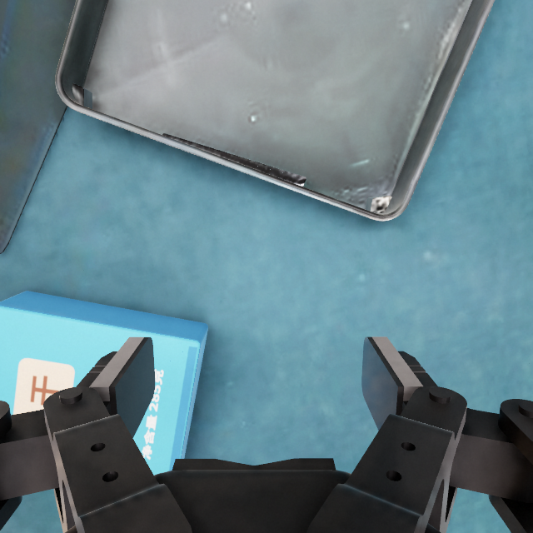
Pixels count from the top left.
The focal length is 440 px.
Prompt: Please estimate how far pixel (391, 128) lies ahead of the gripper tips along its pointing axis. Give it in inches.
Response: Pixel (391, 128): 9.5 inches.

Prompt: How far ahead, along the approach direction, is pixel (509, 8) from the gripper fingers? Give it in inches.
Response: Looks like 9.9 inches.

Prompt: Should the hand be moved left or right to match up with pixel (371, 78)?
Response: It's right for pixel (371, 78).

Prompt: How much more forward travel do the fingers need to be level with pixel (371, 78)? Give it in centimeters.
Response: Looks like 24.3 centimeters.

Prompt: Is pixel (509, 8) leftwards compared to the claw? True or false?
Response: False

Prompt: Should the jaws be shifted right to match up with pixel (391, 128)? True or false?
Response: True

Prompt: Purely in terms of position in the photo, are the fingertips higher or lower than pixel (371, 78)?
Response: The fingertips are lower in the photo.

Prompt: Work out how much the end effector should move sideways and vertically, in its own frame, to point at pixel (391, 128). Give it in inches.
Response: It's 4.3 inches to the right and 3.8 inches up.

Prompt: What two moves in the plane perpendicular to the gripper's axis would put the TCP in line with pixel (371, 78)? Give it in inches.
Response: The alignment correction needed for pixel (371, 78) in the gripper frame is 3.6 inches to the right and 5.4 inches up.

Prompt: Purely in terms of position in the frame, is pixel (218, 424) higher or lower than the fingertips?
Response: In the frame, pixel (218, 424) appears lower than the fingertips.

